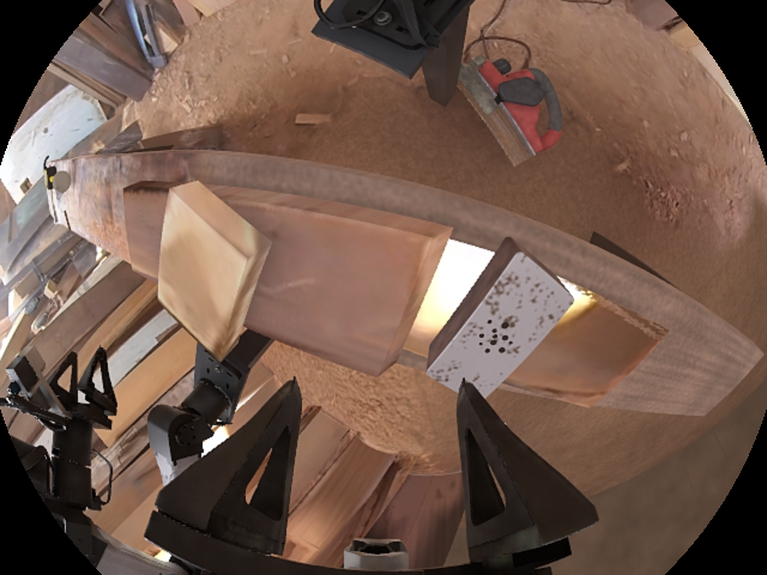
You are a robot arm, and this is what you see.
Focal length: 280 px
Along the direction of approach, how far does the small wooden offcut block seen at (230, 255) lie ahead of the tips in centimetres? Roughly is fine. -> 9
The spot at pixel (438, 336) sideways from the fingers: how far in centimetres? Roughly is fine. -> right 5
Gripper pointing at the white speckled block seen at (477, 325) with under 3 centimetres of offset from its axis? -> no
Between the spot at pixel (591, 368) and the short reddish-brown board seen at (318, 259), which sits closer to the tool tip? -> short reddish-brown board seen at (318, 259)
Is the small wooden offcut block seen at (230, 255) right of the gripper or left of it? -> left
The gripper must shift which way to line up with the spot at pixel (417, 282), left or right? -> right
How much more must the gripper move forward for its fingers to be level with the white speckled block seen at (477, 325) in centimetres? Roughly is fine. -> 7
